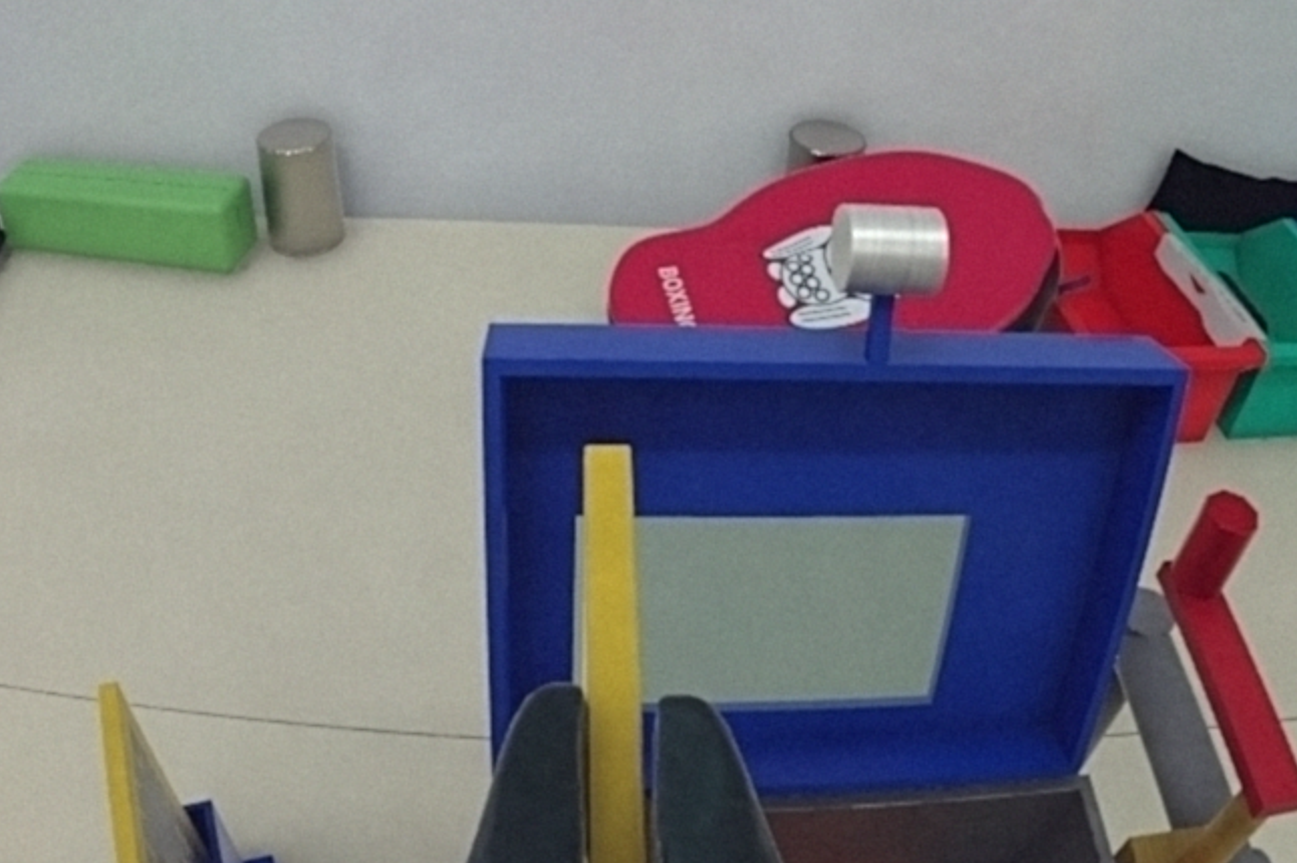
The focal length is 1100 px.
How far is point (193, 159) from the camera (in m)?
0.73
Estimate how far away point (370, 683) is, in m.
0.46
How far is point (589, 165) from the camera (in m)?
0.73
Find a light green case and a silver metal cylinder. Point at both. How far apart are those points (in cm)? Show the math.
Light green case: pixel (111, 203), depth ≈ 67.1 cm
Silver metal cylinder: pixel (294, 181), depth ≈ 67.3 cm
Offset in the image plane ≈ 12.6 cm
Depth offset = 67.3 - 67.1 = 0.2 cm
Total distance = sqrt(offset in the image plane^2 + depth offset^2) = sqrt(12.6^2 + 0.2^2) = 12.6 cm
